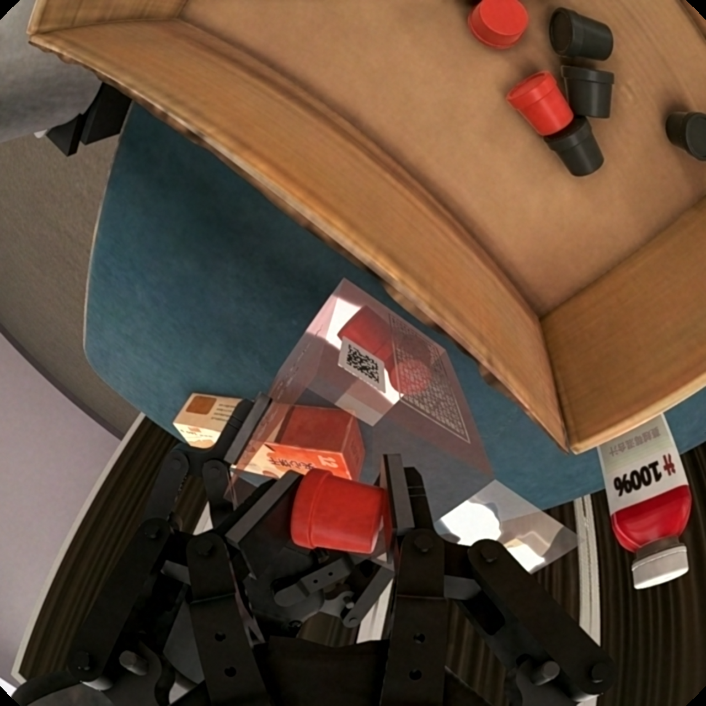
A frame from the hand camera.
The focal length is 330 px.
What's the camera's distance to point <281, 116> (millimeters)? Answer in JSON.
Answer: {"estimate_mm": 121}
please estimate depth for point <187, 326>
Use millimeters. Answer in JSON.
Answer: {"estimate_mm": 323}
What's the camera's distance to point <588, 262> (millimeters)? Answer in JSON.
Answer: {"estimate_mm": 186}
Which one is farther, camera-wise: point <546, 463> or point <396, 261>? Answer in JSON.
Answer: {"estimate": "point <546, 463>"}
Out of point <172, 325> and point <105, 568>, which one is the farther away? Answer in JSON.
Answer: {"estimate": "point <105, 568>"}
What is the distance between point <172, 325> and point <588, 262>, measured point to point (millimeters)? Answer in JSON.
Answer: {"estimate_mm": 388}
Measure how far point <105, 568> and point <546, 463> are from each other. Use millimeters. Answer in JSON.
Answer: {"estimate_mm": 1299}
